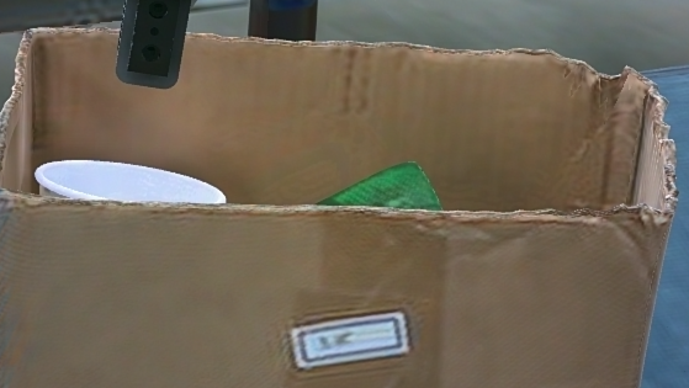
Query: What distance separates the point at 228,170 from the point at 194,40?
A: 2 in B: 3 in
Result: A
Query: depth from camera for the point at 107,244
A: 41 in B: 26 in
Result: A
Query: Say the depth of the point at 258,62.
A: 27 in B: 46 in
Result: B
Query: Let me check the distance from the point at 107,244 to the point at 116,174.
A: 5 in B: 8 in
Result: A
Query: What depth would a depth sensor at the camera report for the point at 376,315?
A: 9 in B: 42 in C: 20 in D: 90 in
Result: B
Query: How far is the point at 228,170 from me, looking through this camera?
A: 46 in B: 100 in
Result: A
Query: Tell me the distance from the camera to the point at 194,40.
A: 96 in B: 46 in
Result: B
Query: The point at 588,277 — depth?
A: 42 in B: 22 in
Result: A
